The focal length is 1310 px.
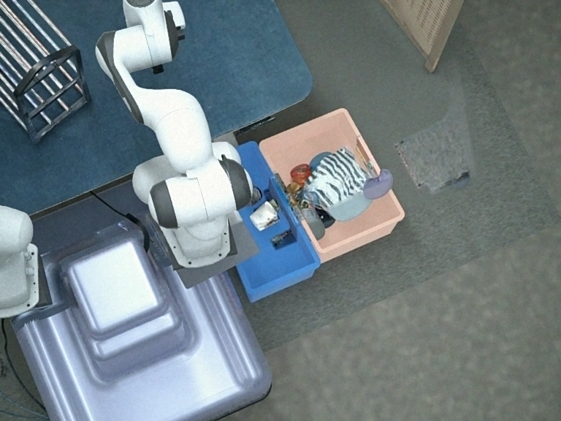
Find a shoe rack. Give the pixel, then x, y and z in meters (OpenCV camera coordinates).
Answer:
(66,53), at (-0.505, -0.369, 3.087)

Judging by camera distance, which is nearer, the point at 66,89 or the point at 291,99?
the point at 66,89

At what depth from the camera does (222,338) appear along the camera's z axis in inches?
144.77

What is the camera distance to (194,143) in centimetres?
267.3

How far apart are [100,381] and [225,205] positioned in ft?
3.629

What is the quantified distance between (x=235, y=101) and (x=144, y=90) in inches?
28.64

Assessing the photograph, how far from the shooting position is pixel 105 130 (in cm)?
345.3

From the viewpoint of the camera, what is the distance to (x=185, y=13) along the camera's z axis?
354.6 cm

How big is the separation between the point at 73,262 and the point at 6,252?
1.180 feet

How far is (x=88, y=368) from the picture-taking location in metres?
3.645

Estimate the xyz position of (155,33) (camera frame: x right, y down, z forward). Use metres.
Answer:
(-0.274, -0.386, 2.865)

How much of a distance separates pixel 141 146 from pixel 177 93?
71.5 centimetres

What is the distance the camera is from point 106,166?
3428 millimetres

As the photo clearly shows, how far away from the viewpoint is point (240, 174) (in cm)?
271.7

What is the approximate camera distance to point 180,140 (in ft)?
8.781

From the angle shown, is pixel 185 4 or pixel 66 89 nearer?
pixel 66 89

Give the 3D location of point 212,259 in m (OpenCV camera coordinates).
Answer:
(-0.173, 0.126, 3.349)
